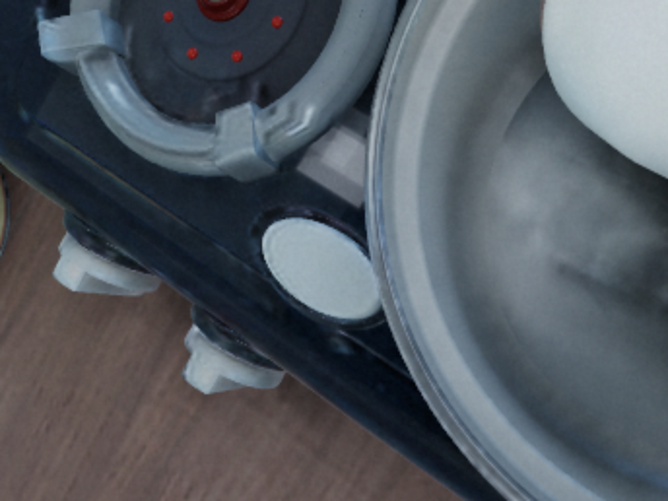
Operator: In terms of depth, which comes first from the camera: the spot at pixel (37, 164) or the spot at pixel (430, 32)?
Robot: The spot at pixel (430, 32)
Operator: In terms of depth, which comes first from the camera: the spot at pixel (206, 121) or the spot at pixel (22, 175)?
Robot: The spot at pixel (206, 121)
Operator: In terms of depth, which comes first from the camera: the spot at pixel (179, 235) or the spot at pixel (303, 406)?
Robot: The spot at pixel (179, 235)
Operator: How much distance lies between the spot at pixel (430, 32) and the spot at pixel (206, 121), point to point?
Robot: About 7.0 cm
Operator: How far are the spot at pixel (303, 406) and the spot at pixel (37, 164) from each other?
Robot: About 9.5 cm
Operator: What's the distance to the spot at pixel (41, 164) from the camera position?
Robot: About 15.5 cm
